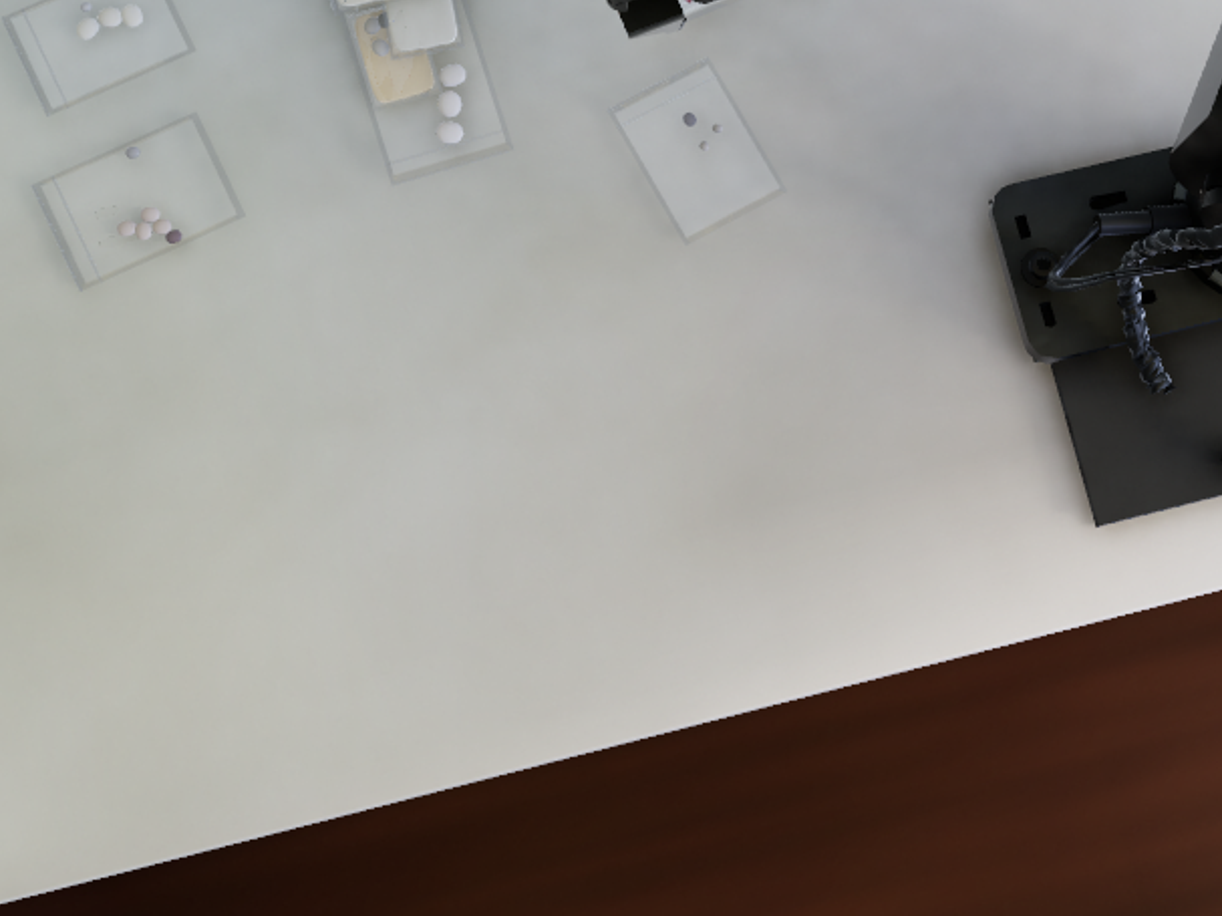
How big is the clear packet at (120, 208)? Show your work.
Physical size ≈ 6.7 cm
Edge pixels: (54, 239), (221, 163)
Apparent size = √((221 − 54)² + (239 − 163)²) = 183 px
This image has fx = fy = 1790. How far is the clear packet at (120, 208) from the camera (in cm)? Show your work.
Depth = focal length × physical size ÷ apparent size = 1790 × 6.7 ÷ 183 = 65.5 cm
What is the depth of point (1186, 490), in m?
0.675
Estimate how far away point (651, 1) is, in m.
0.603
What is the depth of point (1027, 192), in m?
0.684
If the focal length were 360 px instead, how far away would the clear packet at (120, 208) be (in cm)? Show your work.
Depth = focal length × physical size ÷ apparent size = 360 × 6.7 ÷ 183 = 13.2 cm
